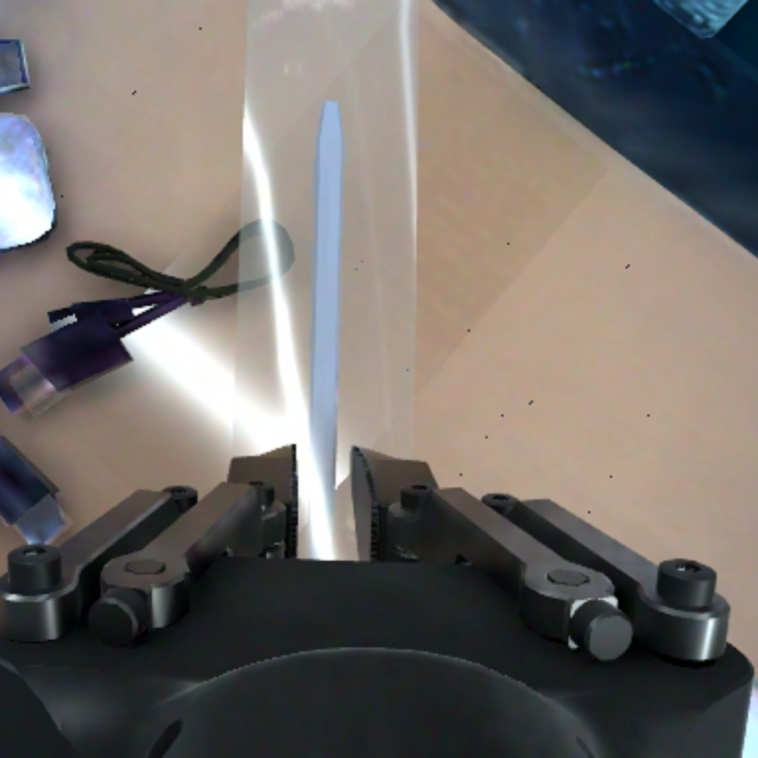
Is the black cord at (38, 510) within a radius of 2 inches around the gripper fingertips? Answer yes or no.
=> no
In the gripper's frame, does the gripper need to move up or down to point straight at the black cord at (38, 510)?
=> down
